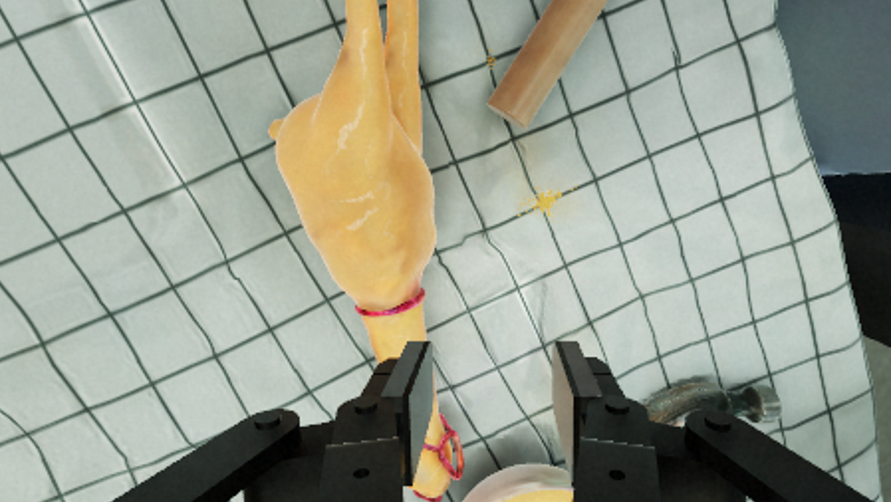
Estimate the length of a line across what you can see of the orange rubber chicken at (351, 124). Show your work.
True size: about 7.9 cm
Opposite edges: (268, 131), (420, 119)
Size in pixels = sqrt((420 - 268)^2 + (131 - 119)^2) = 152 px
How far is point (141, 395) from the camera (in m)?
0.30
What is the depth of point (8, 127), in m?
0.27
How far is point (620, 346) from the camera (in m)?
0.35
